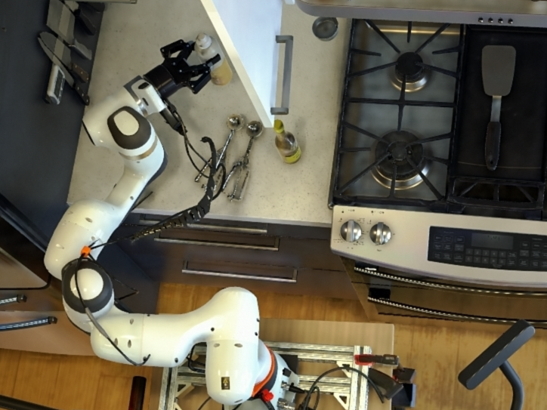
<question>Camera distance of the white cabinet door at pixel (256, 15)? Answer in centimeters.</question>
<answer>244cm</answer>
<question>Measure the straight-line distance from the white capped bottle at pixel (204, 44) to the yellow-capped bottle at pixel (290, 145). Answer in centimeters.</question>
<answer>31cm</answer>
<question>Which of these two is further from the camera: the kitchen drawer at pixel (181, 271), the yellow-capped bottle at pixel (290, 145)?</question>
<answer>the kitchen drawer</answer>
<question>Estimate the true distance between the kitchen drawer at pixel (181, 271) and the white cabinet door at pixel (256, 15). Answer in centimeters.</question>
<answer>149cm</answer>
<question>Work out how far the point at (5, 36) is from the point at (226, 400). Answer in centimeters.</question>
<answer>92cm</answer>
<question>How far away from the viewer does the point at (462, 103) sit? Answer in centimeters.</question>
<answer>302cm</answer>
<question>What's the distance from my viewpoint to the point at (510, 68)? Answer in centimeters.</question>
<answer>298cm</answer>
<question>So how far away from us is the point at (226, 400) in this picture? Answer in centimeters.</question>
<answer>268cm</answer>
